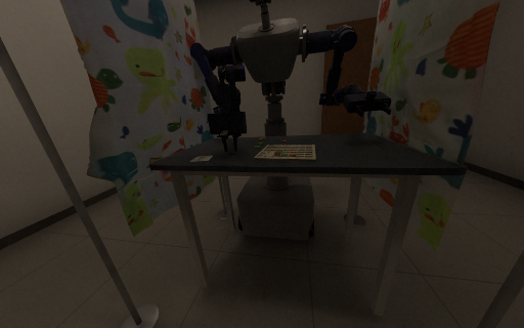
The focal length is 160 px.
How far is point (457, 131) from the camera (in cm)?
43.0
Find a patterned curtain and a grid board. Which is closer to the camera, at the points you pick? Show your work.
Patterned curtain: at (423, 55), depth ≈ 50.0 cm
Grid board: at (301, 152), depth ≈ 64.8 cm
Comparison: 50.0 < 64.8
Answer: patterned curtain
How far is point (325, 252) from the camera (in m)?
1.058
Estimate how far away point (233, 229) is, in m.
1.303
